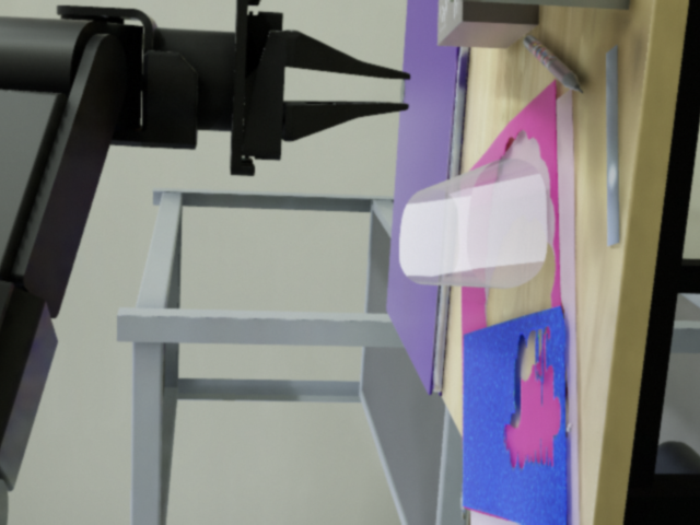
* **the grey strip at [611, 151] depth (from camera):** 27 inches
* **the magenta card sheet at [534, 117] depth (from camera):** 33 inches
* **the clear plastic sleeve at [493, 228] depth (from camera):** 38 inches
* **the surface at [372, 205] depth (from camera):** 96 inches
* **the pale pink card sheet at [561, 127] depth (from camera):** 31 inches
